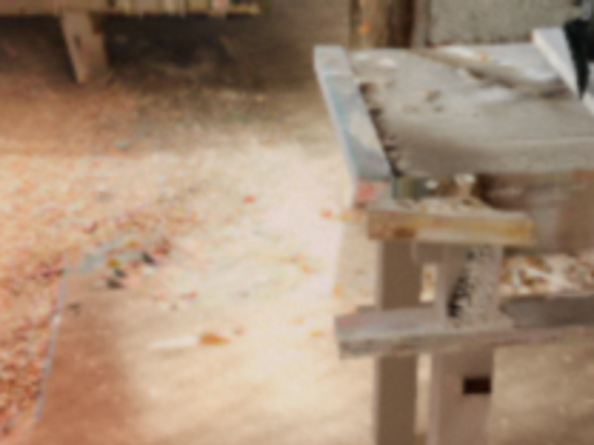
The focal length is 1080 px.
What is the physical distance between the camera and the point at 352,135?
61.70 inches

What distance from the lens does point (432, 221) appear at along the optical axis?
146.1cm

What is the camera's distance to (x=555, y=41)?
1.921 metres

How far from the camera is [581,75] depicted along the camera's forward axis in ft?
5.455

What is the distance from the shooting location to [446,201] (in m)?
1.491

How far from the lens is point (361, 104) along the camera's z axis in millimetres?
1679
